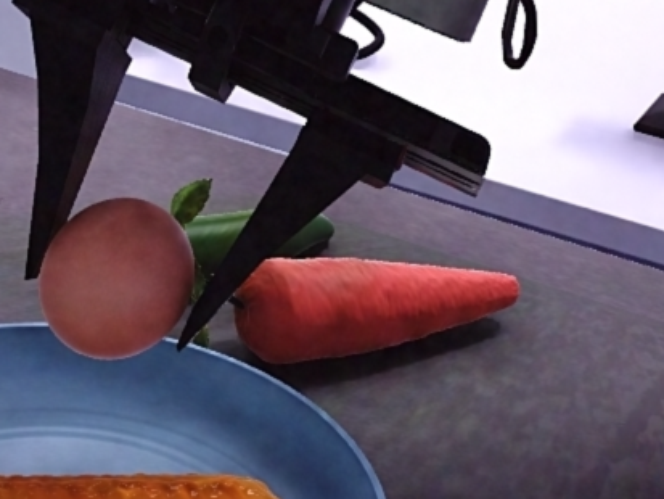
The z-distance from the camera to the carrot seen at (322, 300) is 61 centimeters.
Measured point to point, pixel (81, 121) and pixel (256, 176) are 32 centimeters apart.
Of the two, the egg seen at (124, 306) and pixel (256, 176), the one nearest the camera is the egg seen at (124, 306).
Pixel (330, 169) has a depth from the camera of 45 centimeters.
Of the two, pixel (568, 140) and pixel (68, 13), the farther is pixel (568, 140).
